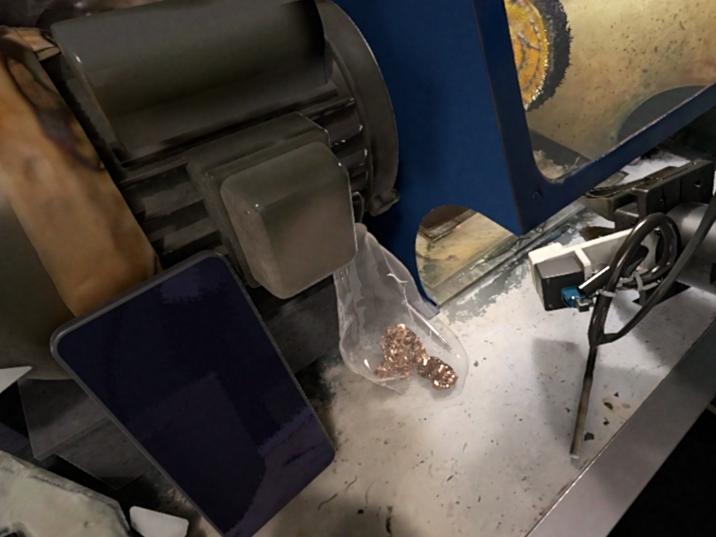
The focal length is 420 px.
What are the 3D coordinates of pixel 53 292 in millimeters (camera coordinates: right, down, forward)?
(-126, 11, 184)

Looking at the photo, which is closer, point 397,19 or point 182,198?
point 182,198

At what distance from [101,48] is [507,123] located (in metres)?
0.186

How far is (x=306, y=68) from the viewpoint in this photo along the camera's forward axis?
22.3 cm

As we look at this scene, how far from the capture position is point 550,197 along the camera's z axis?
0.809 ft

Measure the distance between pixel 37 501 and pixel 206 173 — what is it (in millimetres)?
208

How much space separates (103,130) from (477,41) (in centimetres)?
18.0

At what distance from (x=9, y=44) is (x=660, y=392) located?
431mm

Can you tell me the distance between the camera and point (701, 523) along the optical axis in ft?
1.790

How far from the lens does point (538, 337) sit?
0.339 m

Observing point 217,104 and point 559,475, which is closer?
point 217,104

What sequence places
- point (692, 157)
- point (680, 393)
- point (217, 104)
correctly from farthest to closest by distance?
point (692, 157) > point (680, 393) > point (217, 104)

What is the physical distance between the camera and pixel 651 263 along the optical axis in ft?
0.944

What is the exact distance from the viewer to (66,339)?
0.599ft

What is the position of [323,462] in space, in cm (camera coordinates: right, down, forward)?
(-2.2, 13.0, 27.6)

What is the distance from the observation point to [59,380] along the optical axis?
26.1 cm

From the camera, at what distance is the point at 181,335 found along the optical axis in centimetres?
20.8
